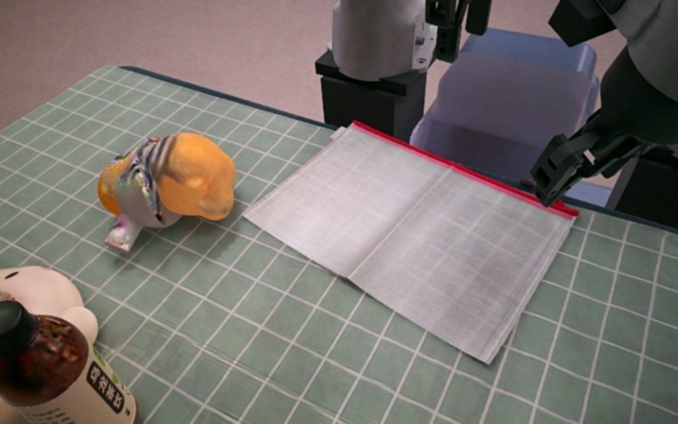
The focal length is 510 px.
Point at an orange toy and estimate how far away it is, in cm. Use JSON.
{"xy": [203, 170], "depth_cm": 56.9}
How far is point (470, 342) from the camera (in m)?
0.51
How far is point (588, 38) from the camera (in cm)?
34.8
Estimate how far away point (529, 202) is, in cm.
63.5
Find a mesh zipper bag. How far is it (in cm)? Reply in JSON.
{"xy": [418, 242], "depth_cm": 59.9}
